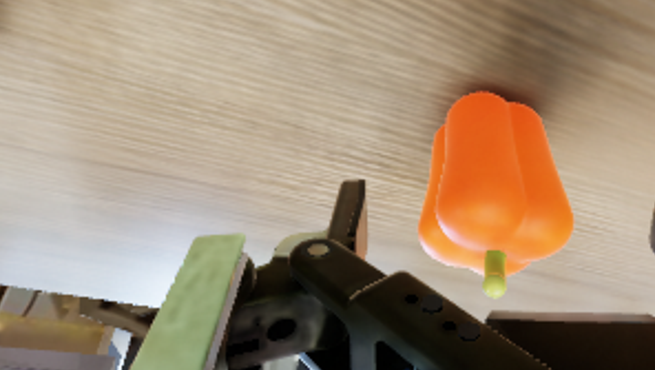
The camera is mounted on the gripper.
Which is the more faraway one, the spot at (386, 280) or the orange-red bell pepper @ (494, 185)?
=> The orange-red bell pepper @ (494, 185)
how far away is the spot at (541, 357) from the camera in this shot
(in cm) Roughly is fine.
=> 8 centimetres
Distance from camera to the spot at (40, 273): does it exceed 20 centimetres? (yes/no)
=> Yes
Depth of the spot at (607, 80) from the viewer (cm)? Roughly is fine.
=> 17 centimetres
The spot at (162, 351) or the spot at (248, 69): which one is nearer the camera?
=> The spot at (162, 351)
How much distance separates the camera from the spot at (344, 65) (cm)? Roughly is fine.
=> 18 centimetres
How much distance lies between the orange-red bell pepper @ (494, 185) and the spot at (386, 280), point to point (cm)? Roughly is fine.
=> 7 centimetres
